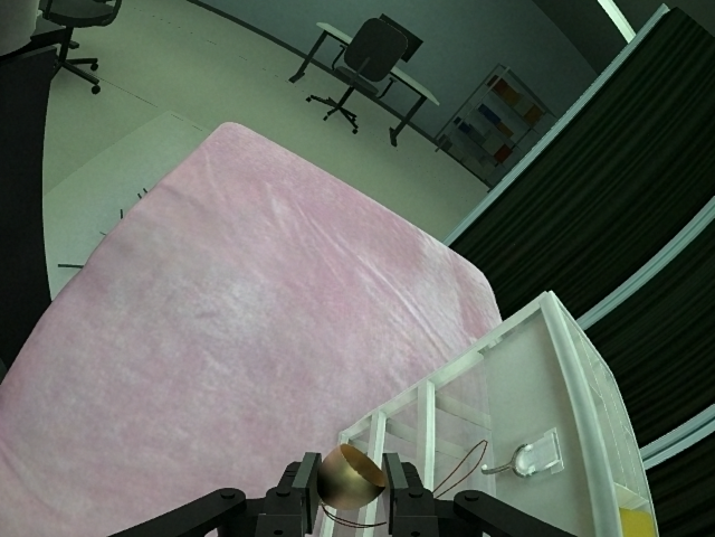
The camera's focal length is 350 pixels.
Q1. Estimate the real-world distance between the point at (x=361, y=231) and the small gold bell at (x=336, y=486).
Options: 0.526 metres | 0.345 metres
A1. 0.526 metres

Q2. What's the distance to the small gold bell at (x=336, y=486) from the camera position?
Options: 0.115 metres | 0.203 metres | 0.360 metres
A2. 0.115 metres

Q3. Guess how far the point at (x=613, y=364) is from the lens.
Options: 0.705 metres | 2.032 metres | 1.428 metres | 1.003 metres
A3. 0.705 metres

